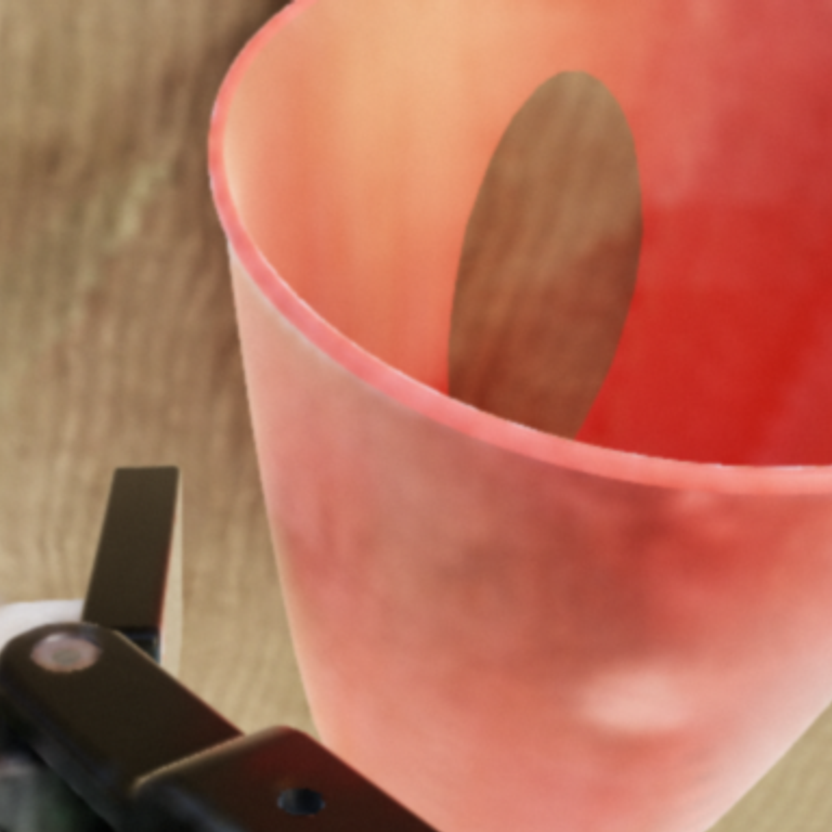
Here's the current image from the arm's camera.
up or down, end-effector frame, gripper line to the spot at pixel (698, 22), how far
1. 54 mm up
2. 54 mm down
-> 1. 54 mm up
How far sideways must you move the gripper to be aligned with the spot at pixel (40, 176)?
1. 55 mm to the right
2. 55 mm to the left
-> 2. 55 mm to the left
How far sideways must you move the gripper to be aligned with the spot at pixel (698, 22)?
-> 17 mm to the right
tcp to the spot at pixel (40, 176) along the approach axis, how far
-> 15 mm
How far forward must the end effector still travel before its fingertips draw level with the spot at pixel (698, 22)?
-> 7 mm
